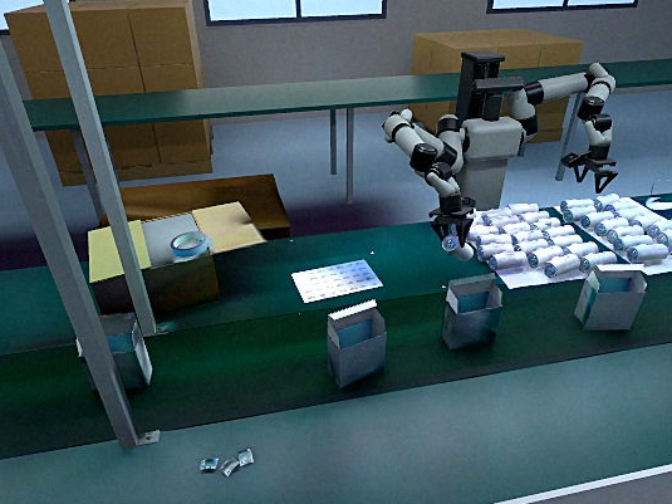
Query: Is the upright carton at (471, 323) out past 2 m from the camera?
Result: No
Query: Is the cardboard box at (221, 220) out past 0.9 m from the camera?
Result: Yes
Query: Is the surface at (411, 483) out past 2 m from the camera?
Result: No
Query: Is the surface at (249, 260) out past 2.2 m from the camera?
Result: No
Query: Is the surface at (621, 200) out past 2.6 m from the camera?
Result: No
Query: Is the surface at (516, 321) out past 0.8 m from the camera?
Result: Yes
Query: depth of the surface at (280, 257)
Report lengths in m.
Result: The estimated depth of the surface at (280, 257) from the camera is 1.447 m.
Query: Report the depth value at the surface at (364, 375). Report lengths in m.
Result: The surface at (364, 375) has a depth from the camera of 1.016 m.
